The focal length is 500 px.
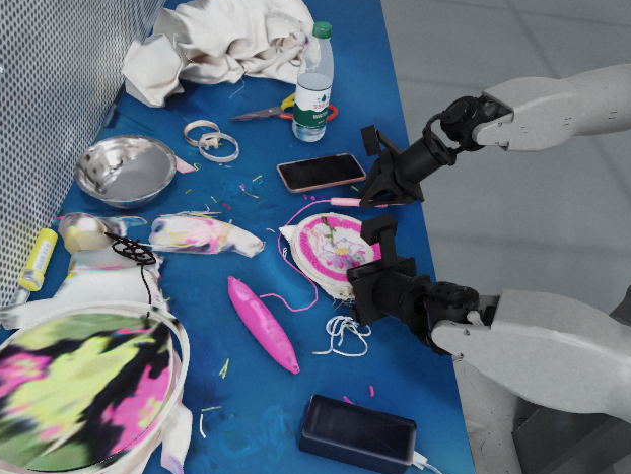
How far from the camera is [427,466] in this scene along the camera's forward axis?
1.953 ft

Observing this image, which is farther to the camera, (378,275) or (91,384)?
(378,275)

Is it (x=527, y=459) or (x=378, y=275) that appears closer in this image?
(x=378, y=275)

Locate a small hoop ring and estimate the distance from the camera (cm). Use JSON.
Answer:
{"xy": [212, 135], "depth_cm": 97.8}

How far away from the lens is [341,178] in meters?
0.95

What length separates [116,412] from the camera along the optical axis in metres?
0.56

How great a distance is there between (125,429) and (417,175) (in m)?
0.54

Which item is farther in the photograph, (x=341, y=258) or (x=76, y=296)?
(x=341, y=258)

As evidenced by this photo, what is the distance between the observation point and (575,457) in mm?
971

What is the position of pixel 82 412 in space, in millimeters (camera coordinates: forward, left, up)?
(554, 256, -193)

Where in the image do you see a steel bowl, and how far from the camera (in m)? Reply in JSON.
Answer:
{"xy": [117, 180], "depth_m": 0.880}

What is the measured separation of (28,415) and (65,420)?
4.2cm

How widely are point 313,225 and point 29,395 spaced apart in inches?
18.05

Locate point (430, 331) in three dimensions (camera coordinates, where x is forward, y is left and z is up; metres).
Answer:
(0.579, -0.133, -0.109)

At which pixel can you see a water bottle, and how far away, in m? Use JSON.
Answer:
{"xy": [313, 66], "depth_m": 0.909}

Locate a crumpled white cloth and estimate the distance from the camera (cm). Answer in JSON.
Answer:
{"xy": [144, 74], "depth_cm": 104.4}

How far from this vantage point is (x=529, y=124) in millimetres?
737

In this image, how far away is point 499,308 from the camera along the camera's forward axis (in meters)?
0.54

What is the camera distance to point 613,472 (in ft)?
3.45

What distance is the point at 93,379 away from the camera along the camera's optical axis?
58.0 centimetres

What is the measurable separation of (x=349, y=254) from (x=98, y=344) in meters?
0.39
